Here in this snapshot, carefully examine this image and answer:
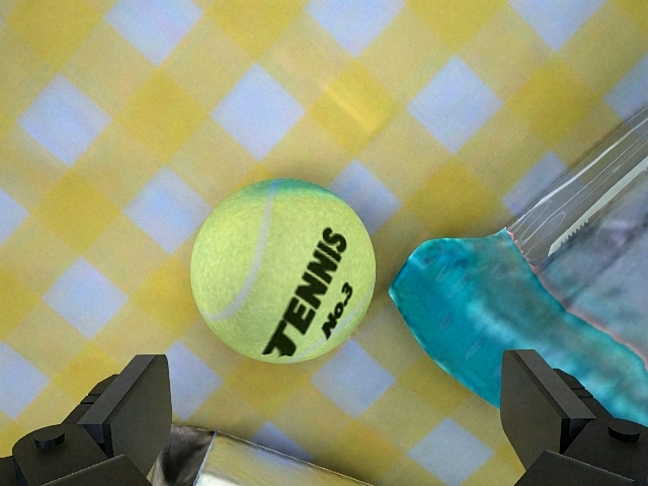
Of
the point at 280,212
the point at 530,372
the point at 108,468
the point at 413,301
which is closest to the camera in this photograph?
the point at 108,468

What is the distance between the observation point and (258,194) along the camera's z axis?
184 mm

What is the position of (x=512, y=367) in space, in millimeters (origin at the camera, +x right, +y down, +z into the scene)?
(45, 30, 135)

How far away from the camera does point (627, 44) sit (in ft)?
0.713

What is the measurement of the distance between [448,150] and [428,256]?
0.149 feet

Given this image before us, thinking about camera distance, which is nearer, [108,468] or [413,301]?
[108,468]

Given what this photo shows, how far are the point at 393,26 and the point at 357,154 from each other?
0.166 ft

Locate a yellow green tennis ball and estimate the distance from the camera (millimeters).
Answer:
(261,284), 171 millimeters

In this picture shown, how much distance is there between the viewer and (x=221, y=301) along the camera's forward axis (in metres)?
0.177

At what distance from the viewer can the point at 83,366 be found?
0.248m

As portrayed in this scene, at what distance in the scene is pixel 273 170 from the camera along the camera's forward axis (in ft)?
0.753

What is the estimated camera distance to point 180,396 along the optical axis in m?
0.250

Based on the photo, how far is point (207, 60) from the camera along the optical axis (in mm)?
222

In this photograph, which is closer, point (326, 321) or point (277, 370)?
point (326, 321)

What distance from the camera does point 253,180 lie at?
0.231 metres

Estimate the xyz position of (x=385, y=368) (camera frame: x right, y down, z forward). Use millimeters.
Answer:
(27, 54, 245)

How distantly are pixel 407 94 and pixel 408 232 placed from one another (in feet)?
0.181

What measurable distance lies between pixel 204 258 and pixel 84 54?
0.106 metres
